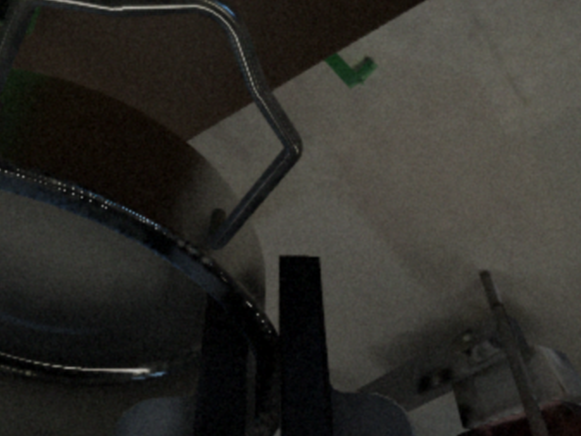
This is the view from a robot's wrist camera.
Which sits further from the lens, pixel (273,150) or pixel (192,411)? pixel (273,150)
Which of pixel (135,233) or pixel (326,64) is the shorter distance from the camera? pixel (135,233)
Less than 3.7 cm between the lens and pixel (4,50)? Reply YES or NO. NO
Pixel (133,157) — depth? 8.3 cm
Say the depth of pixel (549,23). 92.3 cm
